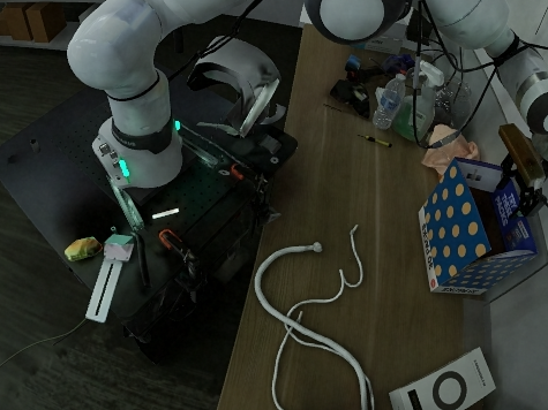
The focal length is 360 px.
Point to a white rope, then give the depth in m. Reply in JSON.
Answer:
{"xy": [285, 319], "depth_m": 0.719}

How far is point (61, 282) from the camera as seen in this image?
1.35 metres

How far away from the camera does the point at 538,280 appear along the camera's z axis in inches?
25.90

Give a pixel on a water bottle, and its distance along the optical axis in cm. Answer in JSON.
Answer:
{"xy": [389, 104], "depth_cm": 103.5}

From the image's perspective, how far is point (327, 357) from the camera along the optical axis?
70.6 centimetres

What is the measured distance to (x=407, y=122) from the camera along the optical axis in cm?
107.3

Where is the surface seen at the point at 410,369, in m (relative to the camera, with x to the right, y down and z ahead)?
(0.310, 0.366, 0.709)

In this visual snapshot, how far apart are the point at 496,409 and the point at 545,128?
62.6 cm

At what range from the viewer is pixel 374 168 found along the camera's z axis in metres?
1.02

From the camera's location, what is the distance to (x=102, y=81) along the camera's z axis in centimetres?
40.8

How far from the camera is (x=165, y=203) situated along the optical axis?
2.408 feet

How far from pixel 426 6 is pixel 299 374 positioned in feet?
2.19

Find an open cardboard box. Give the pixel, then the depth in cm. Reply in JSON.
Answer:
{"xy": [481, 240], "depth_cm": 66.1}

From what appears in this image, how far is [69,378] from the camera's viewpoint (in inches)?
44.78

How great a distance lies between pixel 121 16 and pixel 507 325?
3.289 feet

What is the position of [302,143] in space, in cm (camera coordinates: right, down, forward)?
(8.6, -17.9, 103.8)

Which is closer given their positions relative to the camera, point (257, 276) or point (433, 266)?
point (257, 276)

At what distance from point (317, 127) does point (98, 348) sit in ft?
3.84

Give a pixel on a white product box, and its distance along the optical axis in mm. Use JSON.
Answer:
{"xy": [433, 395], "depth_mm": 623}

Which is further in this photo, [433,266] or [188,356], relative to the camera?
[188,356]

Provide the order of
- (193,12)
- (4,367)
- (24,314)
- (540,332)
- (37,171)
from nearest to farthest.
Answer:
(193,12)
(540,332)
(37,171)
(4,367)
(24,314)

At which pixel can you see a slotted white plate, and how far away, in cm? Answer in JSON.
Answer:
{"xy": [117, 258], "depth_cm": 64.4}
